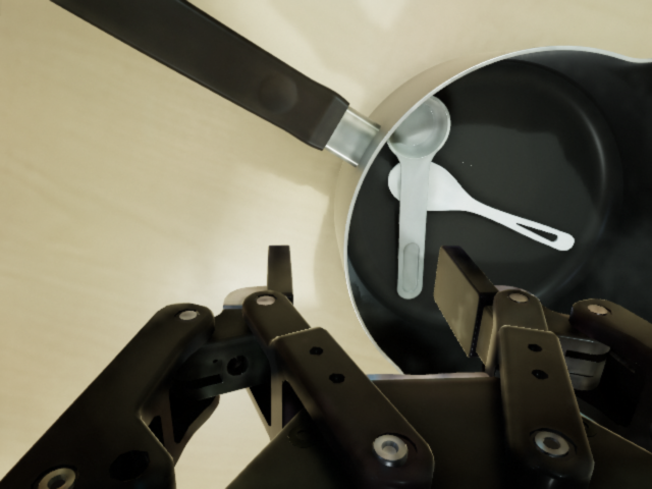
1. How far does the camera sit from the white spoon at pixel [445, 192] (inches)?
13.1 in
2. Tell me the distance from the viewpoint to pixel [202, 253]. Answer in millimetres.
346 mm
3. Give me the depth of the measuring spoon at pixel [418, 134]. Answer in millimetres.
318 mm
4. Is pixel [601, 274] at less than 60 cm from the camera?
Yes
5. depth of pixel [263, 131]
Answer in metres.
0.318 m
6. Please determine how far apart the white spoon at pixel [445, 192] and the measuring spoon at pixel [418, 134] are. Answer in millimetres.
45 mm
